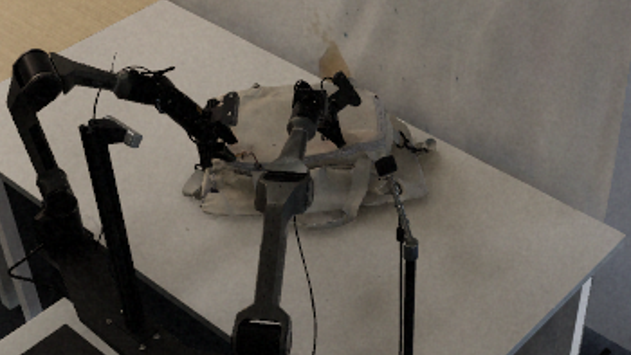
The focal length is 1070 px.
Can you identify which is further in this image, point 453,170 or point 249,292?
point 453,170

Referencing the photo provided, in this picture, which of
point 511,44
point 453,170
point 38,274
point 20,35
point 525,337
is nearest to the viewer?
point 525,337

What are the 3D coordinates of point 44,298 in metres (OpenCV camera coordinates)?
(-0.801, 0.358, 3.216)

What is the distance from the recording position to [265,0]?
2785 millimetres

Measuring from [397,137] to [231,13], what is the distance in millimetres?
763

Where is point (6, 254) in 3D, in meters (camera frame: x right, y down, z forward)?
(-0.835, 0.211, 2.950)

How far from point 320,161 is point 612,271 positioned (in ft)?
3.222

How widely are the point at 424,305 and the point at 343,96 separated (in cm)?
47.3

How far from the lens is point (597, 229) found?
2255 mm

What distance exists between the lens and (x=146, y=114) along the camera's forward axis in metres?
2.632

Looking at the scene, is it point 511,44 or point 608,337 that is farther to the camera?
point 608,337

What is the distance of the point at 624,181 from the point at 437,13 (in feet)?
2.271

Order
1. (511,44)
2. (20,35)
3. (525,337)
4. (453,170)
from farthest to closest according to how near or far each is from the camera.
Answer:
(20,35)
(453,170)
(511,44)
(525,337)

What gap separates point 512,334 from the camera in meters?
2.043

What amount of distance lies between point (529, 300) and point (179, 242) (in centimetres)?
73.9

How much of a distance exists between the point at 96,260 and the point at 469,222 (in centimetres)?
78.7

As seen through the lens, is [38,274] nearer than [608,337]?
No

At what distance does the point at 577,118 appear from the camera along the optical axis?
2.226 metres

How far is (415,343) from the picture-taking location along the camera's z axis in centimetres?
203.7

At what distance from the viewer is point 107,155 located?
180.5cm

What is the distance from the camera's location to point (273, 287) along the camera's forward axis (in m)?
1.864

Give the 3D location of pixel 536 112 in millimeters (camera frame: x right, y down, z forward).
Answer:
(477, -140, 2299)

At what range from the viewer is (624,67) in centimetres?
207.8
